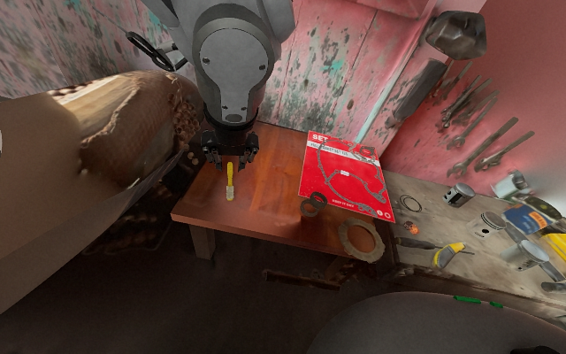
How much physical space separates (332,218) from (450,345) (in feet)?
0.812

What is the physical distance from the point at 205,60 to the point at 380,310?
375 mm

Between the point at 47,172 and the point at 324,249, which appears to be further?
the point at 324,249

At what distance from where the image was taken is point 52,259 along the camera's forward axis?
37.7 centimetres

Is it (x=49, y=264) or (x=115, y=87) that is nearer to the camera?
(x=115, y=87)

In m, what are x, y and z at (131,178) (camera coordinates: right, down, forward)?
(-0.273, 0.002, 0.367)

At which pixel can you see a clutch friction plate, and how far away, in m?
(343, 227), 0.429 m

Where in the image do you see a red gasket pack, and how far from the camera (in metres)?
(322, 170), 0.546 metres

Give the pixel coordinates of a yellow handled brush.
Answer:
(228, 190)

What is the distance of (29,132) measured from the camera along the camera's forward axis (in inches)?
10.19

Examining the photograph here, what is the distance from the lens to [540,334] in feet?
0.960

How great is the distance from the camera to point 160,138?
1.320 ft

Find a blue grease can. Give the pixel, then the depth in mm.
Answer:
(540, 217), 605 mm

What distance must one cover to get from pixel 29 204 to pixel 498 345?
636 mm

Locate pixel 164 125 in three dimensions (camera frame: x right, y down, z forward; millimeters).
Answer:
(-233, -102, 399)

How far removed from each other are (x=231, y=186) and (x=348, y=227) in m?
0.263

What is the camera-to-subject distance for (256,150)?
1.110ft

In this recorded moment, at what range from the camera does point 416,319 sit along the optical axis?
0.920 feet

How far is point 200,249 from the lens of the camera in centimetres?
49.9

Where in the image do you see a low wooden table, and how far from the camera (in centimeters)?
[276,184], 48.5 centimeters

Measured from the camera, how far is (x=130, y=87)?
0.355m

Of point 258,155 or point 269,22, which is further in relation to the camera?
point 258,155
